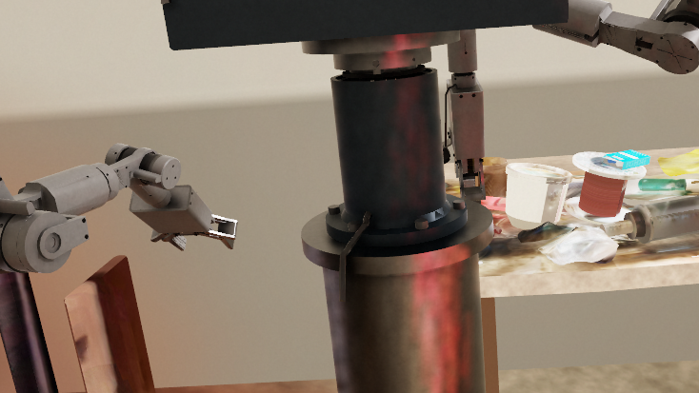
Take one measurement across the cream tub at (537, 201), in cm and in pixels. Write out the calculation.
Actual span ≈ 10.0 cm
Edges: (505, 198), (562, 206)
Apparent span = sqrt((562 - 505)^2 + (206 - 198)^2) = 58 px
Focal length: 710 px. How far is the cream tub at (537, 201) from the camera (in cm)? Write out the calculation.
Distance from the camera = focal length * actual span / apparent span = 710 * 10.0 / 58 = 122.4 cm
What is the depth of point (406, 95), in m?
0.53
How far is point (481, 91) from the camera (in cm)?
93.4
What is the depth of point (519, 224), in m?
1.24
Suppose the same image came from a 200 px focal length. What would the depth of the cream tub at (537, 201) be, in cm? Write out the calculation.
Distance from the camera = focal length * actual span / apparent span = 200 * 10.0 / 58 = 34.5 cm
